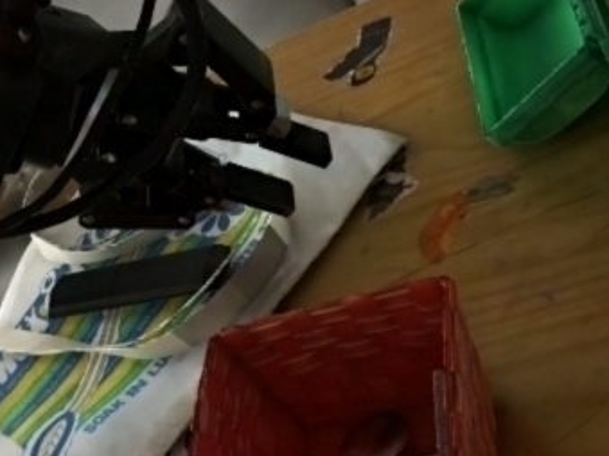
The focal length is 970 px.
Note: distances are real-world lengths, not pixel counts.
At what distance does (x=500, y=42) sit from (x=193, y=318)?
266 millimetres

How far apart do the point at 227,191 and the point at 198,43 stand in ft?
0.637

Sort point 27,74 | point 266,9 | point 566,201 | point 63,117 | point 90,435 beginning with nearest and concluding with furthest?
1. point 27,74
2. point 63,117
3. point 566,201
4. point 90,435
5. point 266,9

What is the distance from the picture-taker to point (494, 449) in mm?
455

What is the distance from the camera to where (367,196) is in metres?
0.629

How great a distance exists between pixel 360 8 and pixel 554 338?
0.375m

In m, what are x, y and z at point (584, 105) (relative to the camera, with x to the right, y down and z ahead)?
(0.156, -0.068, 0.559)

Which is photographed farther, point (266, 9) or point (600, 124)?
point (266, 9)

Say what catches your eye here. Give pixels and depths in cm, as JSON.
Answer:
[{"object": "silver spoon", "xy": [356, 449], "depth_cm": 48.6}]

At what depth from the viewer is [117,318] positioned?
0.672m

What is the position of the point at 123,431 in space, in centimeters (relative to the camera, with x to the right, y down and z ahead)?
(-11.0, 12.4, 58.3)

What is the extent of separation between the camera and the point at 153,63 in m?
0.425

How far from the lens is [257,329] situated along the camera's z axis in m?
0.475

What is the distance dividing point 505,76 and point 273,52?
24.2cm

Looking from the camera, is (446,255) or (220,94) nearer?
(220,94)

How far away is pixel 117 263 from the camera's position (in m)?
0.714

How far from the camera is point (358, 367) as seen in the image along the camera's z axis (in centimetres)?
49.0

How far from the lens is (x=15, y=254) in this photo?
63.07 inches
